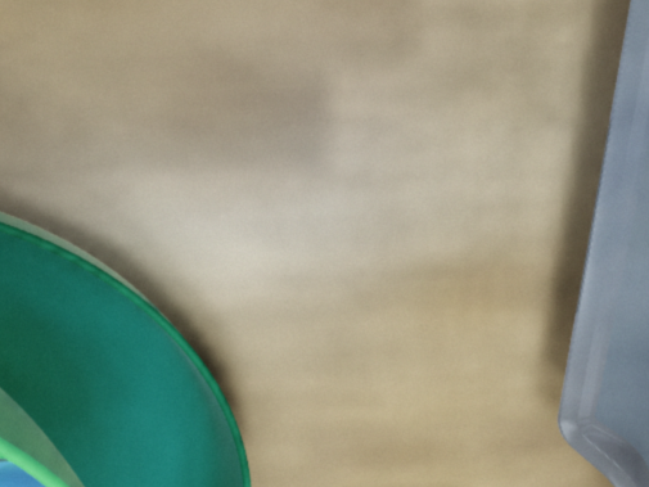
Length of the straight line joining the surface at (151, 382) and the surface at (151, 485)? 34 mm
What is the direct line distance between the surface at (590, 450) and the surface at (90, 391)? 125 mm
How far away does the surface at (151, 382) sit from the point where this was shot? 316 mm
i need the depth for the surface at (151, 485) 333 mm
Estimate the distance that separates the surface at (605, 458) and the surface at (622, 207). 70 mm
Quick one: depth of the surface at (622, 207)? 288 mm
